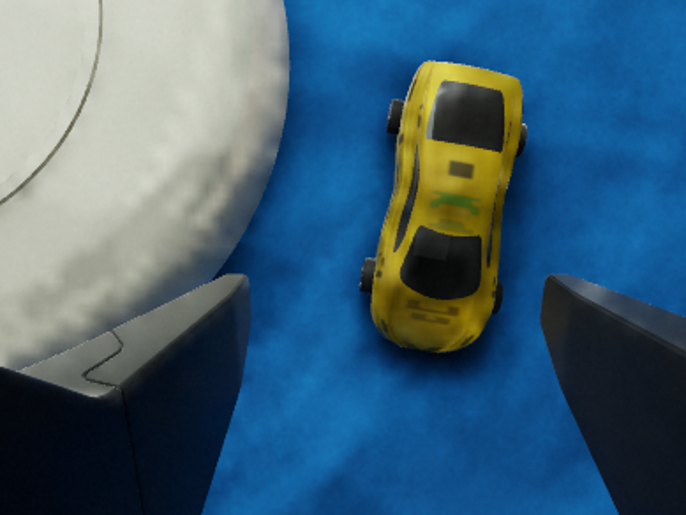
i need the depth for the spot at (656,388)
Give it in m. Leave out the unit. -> 0.077
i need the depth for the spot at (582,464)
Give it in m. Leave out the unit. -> 0.170
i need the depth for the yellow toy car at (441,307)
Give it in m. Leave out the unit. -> 0.157
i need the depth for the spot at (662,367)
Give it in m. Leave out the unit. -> 0.076
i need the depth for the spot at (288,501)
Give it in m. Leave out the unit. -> 0.164
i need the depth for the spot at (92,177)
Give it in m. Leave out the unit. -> 0.142
